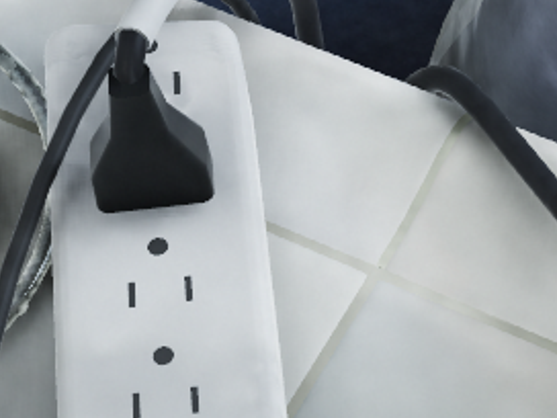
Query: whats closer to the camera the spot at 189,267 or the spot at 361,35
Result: Of the spot at 189,267 and the spot at 361,35, nearest the camera position is the spot at 189,267.
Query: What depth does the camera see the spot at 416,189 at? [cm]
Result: The scene depth at the spot at 416,189 is 60.8 cm.
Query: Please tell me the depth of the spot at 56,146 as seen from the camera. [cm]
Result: The z-distance from the camera to the spot at 56,146 is 57.9 cm.
